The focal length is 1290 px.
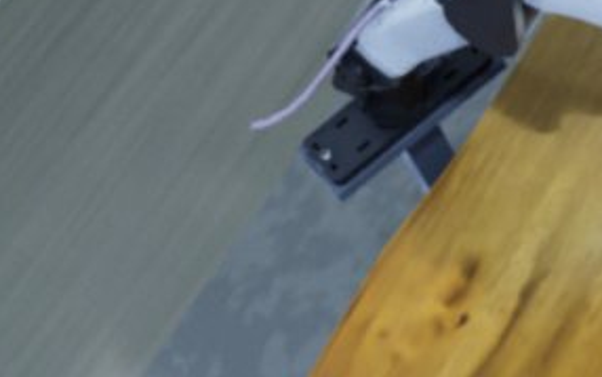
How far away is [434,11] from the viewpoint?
98.2 cm

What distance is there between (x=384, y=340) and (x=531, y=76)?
0.977ft

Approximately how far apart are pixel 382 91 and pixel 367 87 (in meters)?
0.019

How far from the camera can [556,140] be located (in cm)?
119.5

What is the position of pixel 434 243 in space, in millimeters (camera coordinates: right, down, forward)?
(124, 51, 1189)

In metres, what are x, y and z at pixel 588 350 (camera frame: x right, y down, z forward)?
(0.242, 0.137, 1.077)

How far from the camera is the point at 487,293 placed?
1141mm

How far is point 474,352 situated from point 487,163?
193mm

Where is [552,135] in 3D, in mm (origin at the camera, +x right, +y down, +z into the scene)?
(236, -49, 1199)

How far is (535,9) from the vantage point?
90.4 cm

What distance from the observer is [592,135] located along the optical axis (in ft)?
3.877

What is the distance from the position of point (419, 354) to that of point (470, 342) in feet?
0.153

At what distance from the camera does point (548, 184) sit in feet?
3.852

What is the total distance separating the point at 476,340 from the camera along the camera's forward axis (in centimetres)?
112.2

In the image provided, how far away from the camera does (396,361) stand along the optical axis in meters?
1.143

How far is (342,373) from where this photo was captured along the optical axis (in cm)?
115.8
